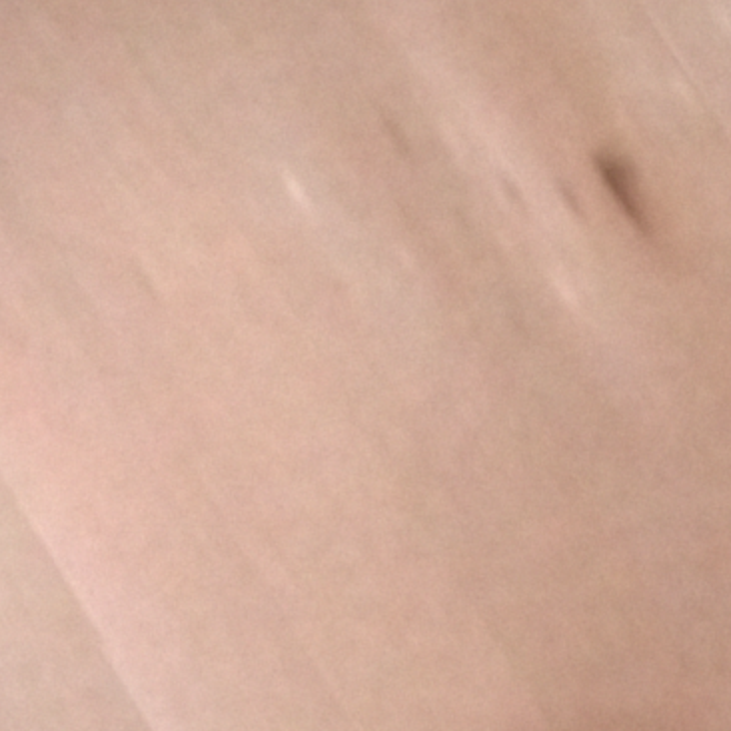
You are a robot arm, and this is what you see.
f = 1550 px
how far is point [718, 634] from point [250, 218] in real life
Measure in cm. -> A string stretched from point [250, 218] to point [718, 634] would measure 12.7 centimetres.
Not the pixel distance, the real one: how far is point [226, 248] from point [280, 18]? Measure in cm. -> Point [280, 18] lies at a distance from point [226, 248] of about 5.0 centimetres.
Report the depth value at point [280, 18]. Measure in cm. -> In this image, the depth of point [280, 18] is roughly 32.2 centimetres.
